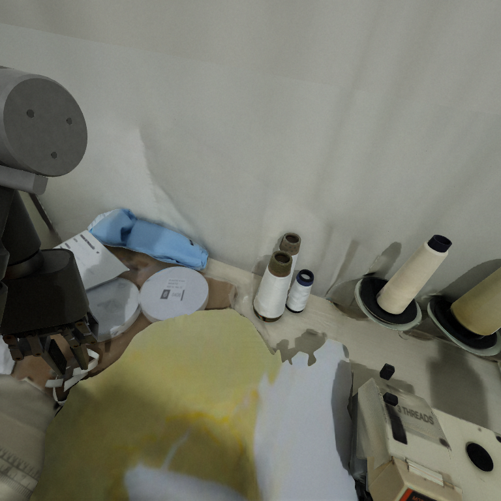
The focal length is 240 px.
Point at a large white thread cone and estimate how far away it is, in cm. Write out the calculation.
Location: (273, 309)
Edges: (260, 283), (288, 289)
Apparent size = sqrt((288 - 260)^2 + (289 - 283)^2) = 29 px
Physical size ≈ 6.1 cm
Distance from the camera = focal length * physical size / apparent size = 240 * 6.1 / 29 = 50.5 cm
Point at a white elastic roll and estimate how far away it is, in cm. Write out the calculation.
Location: (185, 288)
Edges: (138, 300), (207, 284)
Apparent size = sqrt((207 - 138)^2 + (300 - 284)^2) = 71 px
Physical size ≈ 15.3 cm
Distance from the camera = focal length * physical size / apparent size = 240 * 15.3 / 71 = 51.7 cm
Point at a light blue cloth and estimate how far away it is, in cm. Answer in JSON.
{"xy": [115, 230], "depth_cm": 64.5}
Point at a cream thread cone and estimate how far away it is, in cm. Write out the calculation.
Location: (407, 275)
Edges: (383, 309), (447, 238)
Apparent size = sqrt((447 - 383)^2 + (309 - 238)^2) = 96 px
Physical size ≈ 16.4 cm
Distance from the camera = focal length * physical size / apparent size = 240 * 16.4 / 96 = 41.0 cm
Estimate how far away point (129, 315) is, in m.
0.495
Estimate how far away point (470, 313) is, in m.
0.425
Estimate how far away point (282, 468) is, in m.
0.300
